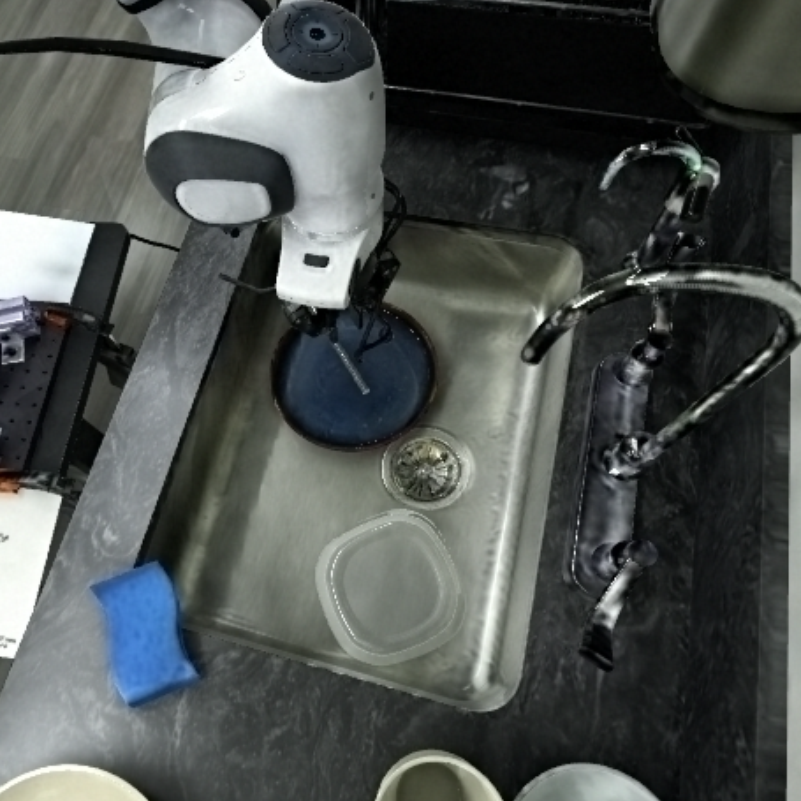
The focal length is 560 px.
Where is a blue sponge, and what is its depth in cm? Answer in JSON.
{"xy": [154, 606], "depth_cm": 53.4}
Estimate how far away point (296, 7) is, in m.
0.35
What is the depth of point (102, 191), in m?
1.86
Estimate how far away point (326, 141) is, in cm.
37.3
